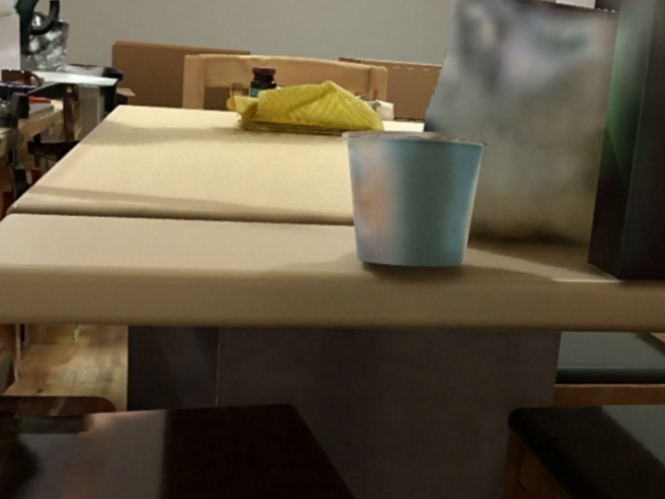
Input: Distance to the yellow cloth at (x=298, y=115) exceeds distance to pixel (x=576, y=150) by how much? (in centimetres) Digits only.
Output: 71
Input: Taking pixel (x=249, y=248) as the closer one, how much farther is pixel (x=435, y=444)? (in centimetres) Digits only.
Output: 63
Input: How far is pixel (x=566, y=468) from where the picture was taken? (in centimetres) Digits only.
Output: 101
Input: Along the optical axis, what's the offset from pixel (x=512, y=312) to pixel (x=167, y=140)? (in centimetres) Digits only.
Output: 63
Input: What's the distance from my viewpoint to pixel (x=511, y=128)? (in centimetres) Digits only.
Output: 68
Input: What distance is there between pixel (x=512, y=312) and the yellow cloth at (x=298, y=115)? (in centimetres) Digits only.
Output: 86
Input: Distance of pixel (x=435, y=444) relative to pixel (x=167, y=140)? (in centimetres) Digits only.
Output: 54
